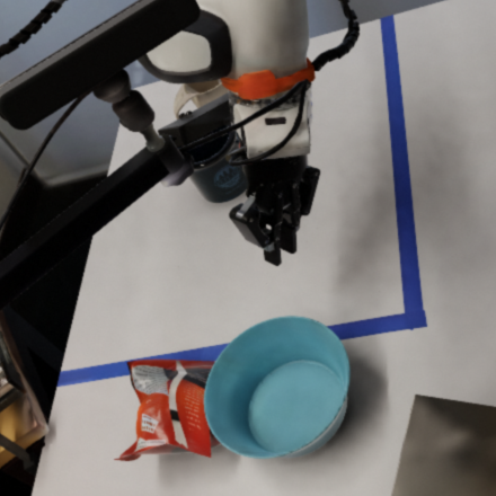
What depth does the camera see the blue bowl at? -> Depth: 930 millimeters.
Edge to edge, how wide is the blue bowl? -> It measures about 170 millimeters.
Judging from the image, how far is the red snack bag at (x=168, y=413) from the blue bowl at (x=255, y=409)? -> They're about 111 millimeters apart.
